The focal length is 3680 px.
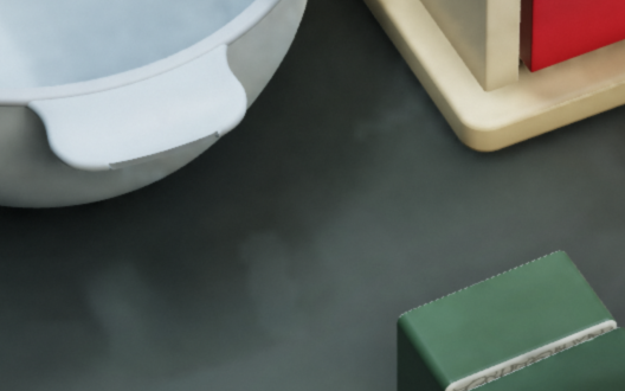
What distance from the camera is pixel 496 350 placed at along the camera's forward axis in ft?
2.28

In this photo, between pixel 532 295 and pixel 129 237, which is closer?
pixel 532 295

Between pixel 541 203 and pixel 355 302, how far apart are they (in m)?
0.05

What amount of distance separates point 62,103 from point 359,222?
7.9 centimetres

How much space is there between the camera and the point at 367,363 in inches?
29.15

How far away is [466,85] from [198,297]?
0.249 ft

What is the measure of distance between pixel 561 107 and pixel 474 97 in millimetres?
19

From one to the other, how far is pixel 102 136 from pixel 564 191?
0.361 ft

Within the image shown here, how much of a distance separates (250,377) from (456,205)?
0.205 feet

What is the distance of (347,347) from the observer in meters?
0.74

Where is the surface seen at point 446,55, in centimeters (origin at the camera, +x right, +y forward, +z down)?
(2.9, 78.5, -3.0)

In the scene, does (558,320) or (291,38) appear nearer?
(558,320)

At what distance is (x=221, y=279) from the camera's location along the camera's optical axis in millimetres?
756

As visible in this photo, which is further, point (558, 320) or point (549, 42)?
point (549, 42)

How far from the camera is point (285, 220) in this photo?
767 mm

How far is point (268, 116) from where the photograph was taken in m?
0.79

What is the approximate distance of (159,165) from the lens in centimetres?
75.3

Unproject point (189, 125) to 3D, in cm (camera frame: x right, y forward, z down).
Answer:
(-2.4, 71.5, -1.4)

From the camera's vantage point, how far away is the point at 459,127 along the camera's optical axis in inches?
30.56

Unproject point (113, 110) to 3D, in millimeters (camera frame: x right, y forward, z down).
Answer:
(-39, 717, -17)

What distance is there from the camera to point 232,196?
772 mm
